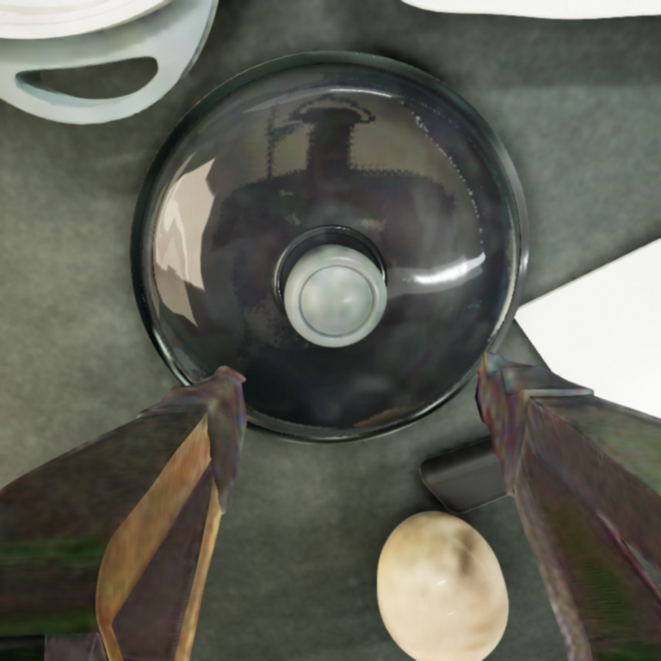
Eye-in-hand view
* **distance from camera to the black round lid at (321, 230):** 18.0 cm
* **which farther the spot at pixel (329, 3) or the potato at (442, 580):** The potato at (442, 580)
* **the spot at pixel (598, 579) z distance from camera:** 10.9 cm
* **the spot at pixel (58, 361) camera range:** 21.5 cm
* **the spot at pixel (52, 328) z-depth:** 21.0 cm
